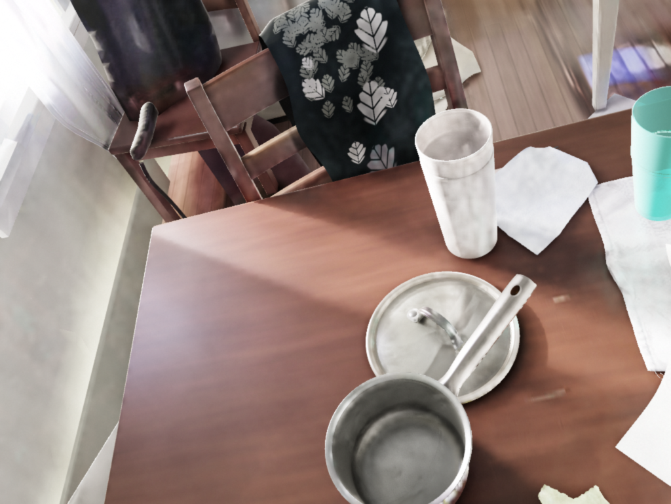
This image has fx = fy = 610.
Depth reading at the point at (181, 258), in centimeters? Round it. Format: JSON
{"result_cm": 100}
Estimate how far from the lens the chair located at (153, 128) is. In centimeters, please. Round it. Format: JSON
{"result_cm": 170}
Which is closer to where the photo was taken from, the point at (232, 489) or the white paper located at (525, 215)? Format: JSON
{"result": "point at (232, 489)"}
